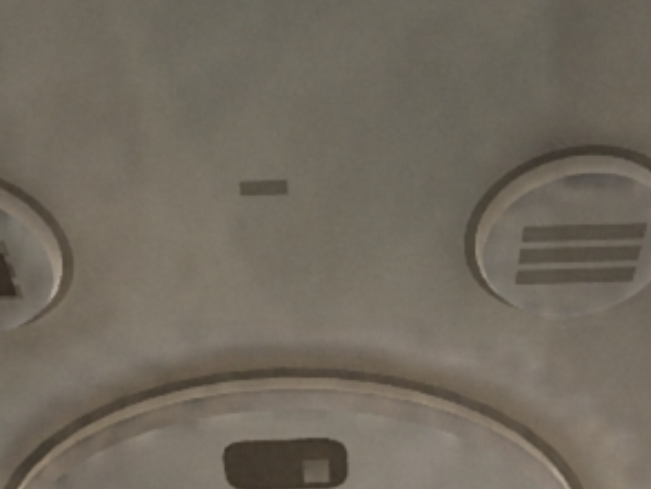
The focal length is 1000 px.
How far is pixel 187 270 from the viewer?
36 mm

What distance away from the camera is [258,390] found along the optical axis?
40 mm

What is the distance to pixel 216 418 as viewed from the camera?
40mm

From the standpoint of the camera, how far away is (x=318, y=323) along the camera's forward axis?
0.038 meters

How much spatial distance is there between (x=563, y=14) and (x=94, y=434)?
0.025 m

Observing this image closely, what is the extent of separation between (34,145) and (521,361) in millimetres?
20

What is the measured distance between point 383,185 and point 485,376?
0.45 inches

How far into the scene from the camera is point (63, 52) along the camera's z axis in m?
0.030

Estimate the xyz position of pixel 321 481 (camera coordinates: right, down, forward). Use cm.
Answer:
(0.0, 1.0, 4.3)

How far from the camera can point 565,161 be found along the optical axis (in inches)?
1.30

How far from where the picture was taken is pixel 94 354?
0.039 meters

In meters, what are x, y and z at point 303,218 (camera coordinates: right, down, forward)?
(-0.001, -0.001, 0.035)

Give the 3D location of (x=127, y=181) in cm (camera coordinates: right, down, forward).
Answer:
(-0.7, -0.2, 3.4)

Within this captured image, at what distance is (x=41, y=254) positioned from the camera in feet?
0.113

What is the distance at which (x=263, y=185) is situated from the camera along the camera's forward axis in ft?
0.110
